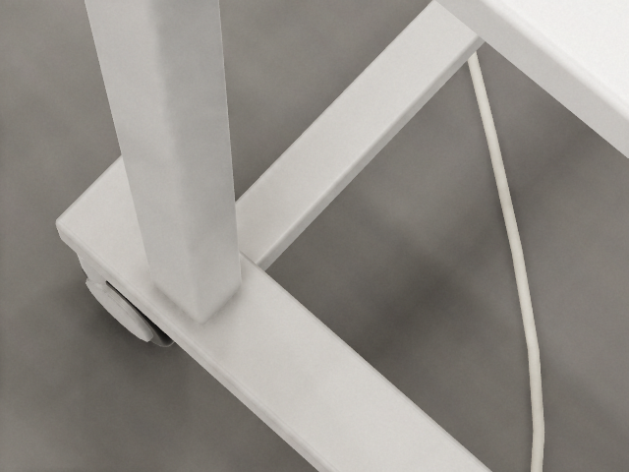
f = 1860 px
Is distance camera to the spot at pixel (257,40) smaller than 0.8 m? Return a boolean. false
Is distance camera to the white wheeled table seen at (286,366) smaller than 2 m? Return a boolean. true
Is distance camera to the spot at pixel (92,94) smaller than 1 m? Return a boolean. false
Is distance camera to the spot at pixel (380,143) smaller than 0.46 m? Return a boolean. false
Is distance camera to the spot at pixel (543,313) smaller than 0.8 m? Return a boolean. false
Is distance camera to the spot at pixel (49,464) smaller than 0.72 m? Return a boolean. false
